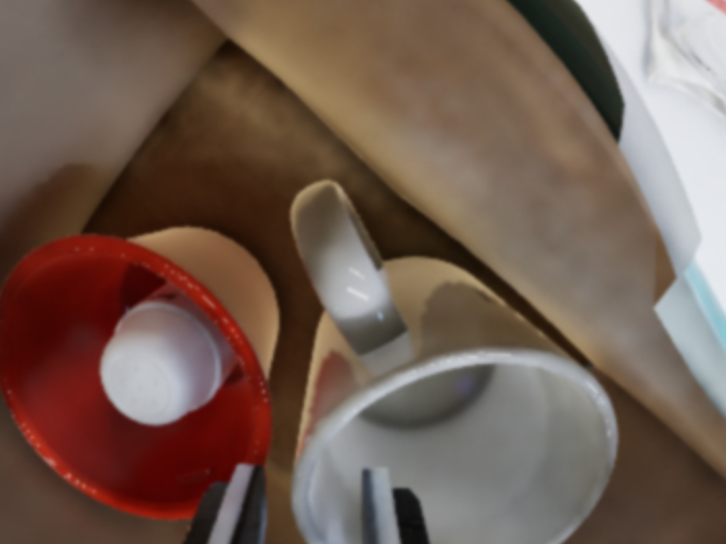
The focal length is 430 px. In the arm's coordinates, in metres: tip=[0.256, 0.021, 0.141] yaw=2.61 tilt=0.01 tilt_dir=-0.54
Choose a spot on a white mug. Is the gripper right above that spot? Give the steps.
White mug: at (503, 387)
Spot straight below the gripper: (326, 368)
Gap right in the picture ~ 0.072 m
Gap up in the picture ~ -0.002 m
Picture right, in the arm's axes = (cos(yaw), sin(yaw)) = (cos(2.61), sin(2.61)) = (-0.862, 0.507)
Picture up, in the arm's axes = (-sin(yaw), cos(yaw)) = (-0.507, -0.862)
Move = gap right * picture right + gap up * picture up = 0.072 * (-0.862, 0.507) + (-0.002) * (-0.507, -0.862) = (-0.061, 0.038) m
New position = tip + move = (0.256, 0.021) + (-0.061, 0.038) = (0.195, 0.059) m
Length of the move = sqrt((-0.061)**2 + 0.038**2) = 0.072 m
Lined up (within 0.02 m)? 0.072 >= 0.02, so no
